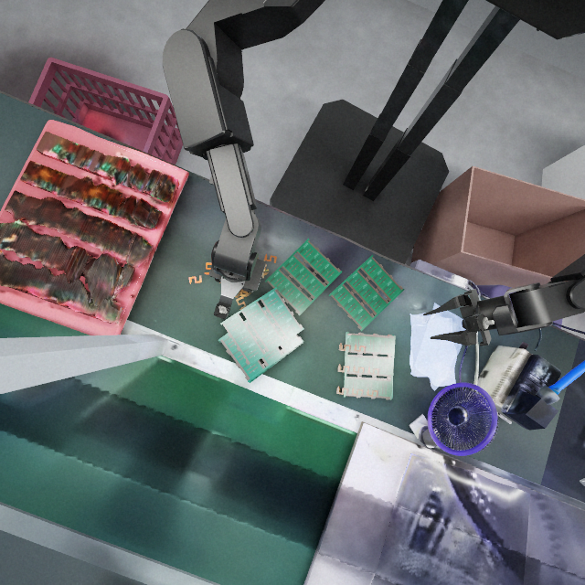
the spot at column 430, row 423 depth from viewpoint: 26.9 inches
viewer distance to the spot at column 311, row 62: 66.1 inches
the purple desk fan at column 458, row 425 or the spot at column 399, row 365 in front: The purple desk fan at column 458, row 425
depth offset the spot at column 179, row 319 relative to the grey post at column 60, row 356: 15.9 inches
